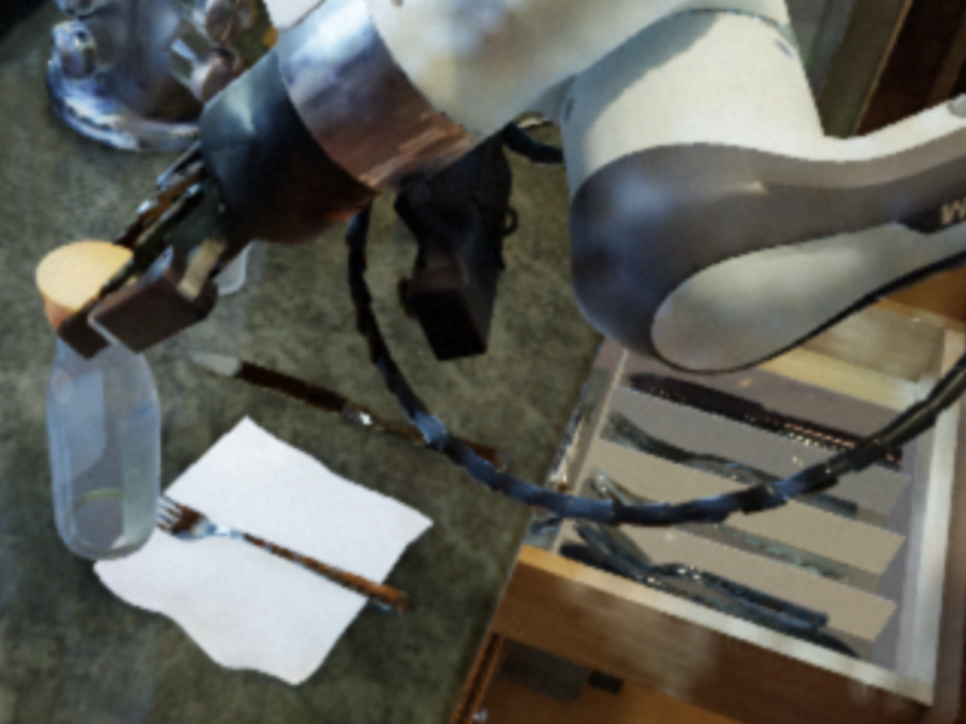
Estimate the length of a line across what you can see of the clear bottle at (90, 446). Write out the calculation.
Actual span ≈ 5.7 cm
Opposite edges: (49, 446), (159, 446)
Span in the image = 159 - 49 = 110 px
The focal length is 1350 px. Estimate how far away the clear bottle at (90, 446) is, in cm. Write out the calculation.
Depth = focal length × actual span / span in the image = 1350 × 5.7 / 110 = 70.0 cm
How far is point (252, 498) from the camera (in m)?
0.843
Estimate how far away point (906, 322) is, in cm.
119.0
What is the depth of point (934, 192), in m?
0.445
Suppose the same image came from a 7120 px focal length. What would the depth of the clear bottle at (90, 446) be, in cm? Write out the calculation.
Depth = focal length × actual span / span in the image = 7120 × 5.7 / 110 = 368.9 cm
